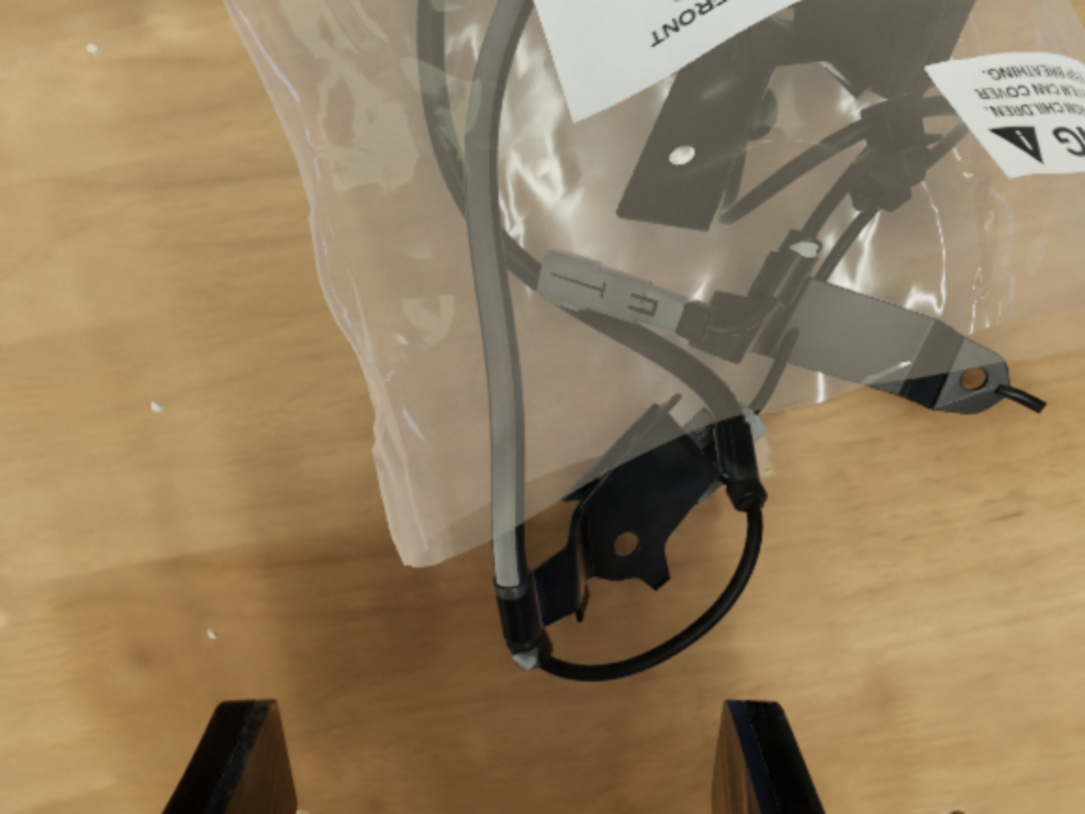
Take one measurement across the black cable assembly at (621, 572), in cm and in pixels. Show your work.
Actual size ≈ 7.4 cm
Opposite edges: (502, 633), (765, 501)
Apparent size = sqrt((765 - 502)^2 + (633 - 501)^2) = 294 px
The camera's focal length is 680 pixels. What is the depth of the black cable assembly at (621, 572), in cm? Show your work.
Depth = focal length * actual size / apparent size = 680 * 7.4 / 294 = 17.1 cm
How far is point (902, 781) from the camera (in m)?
0.23
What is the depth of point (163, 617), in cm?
22.6
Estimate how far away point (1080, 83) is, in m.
0.12
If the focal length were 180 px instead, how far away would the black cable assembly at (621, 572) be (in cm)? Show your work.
Depth = focal length * actual size / apparent size = 180 * 7.4 / 294 = 4.5 cm
